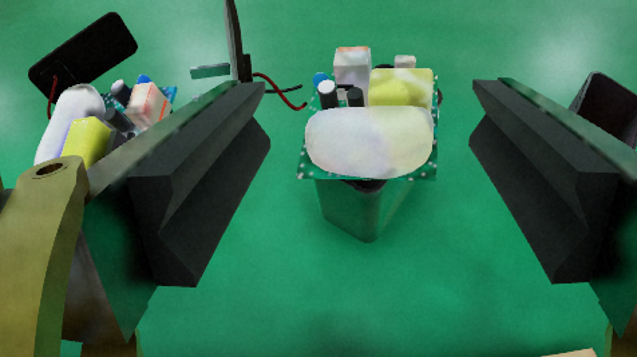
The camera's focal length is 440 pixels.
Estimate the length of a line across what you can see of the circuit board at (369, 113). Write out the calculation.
Physical size: about 4.6 cm
Endpoints: (309, 112), (437, 115)
Apparent size = sqrt((437 - 309)^2 + (115 - 112)^2) = 128 px
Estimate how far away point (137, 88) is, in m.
0.142
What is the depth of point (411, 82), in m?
0.133
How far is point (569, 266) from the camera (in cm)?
6.4
